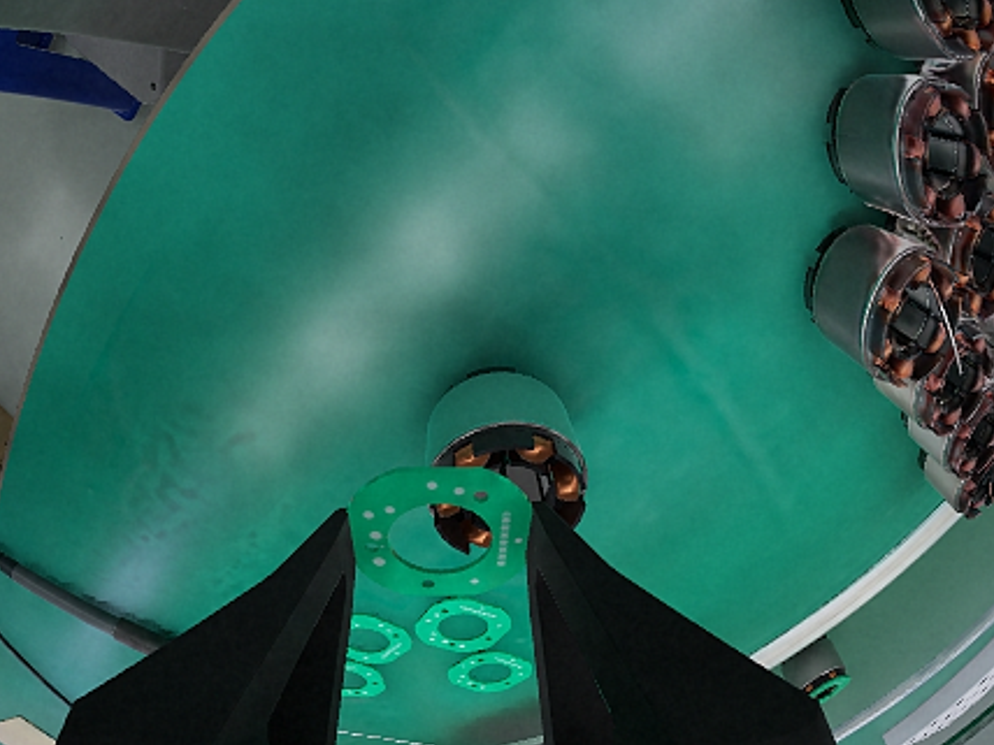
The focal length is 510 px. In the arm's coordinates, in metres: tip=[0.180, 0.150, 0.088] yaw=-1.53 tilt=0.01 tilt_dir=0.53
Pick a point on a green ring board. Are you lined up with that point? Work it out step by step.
Green ring board: at (477, 606)
Where the gripper would land: (440, 487)
Gap right in the image ≈ 0.016 m
Gap up in the image ≈ -0.103 m
Image right, in the arm's axes = (cos(yaw), sin(yaw)) = (cos(-1.53), sin(-1.53)) = (0.041, -0.999)
Image up, in the arm's axes = (-sin(yaw), cos(yaw)) = (0.999, 0.041)
Move = gap right * image right + gap up * image up = 0.016 * (0.041, -0.999) + (-0.103) * (0.999, 0.041) = (-0.102, -0.020) m
New position = tip + move = (0.180, 0.150) + (-0.102, -0.020) = (0.078, 0.130) m
Distance to move = sqrt((-0.102)^2 + (-0.020)^2) = 0.104 m
Lined up (within 0.02 m)? 0.104 >= 0.02, so no
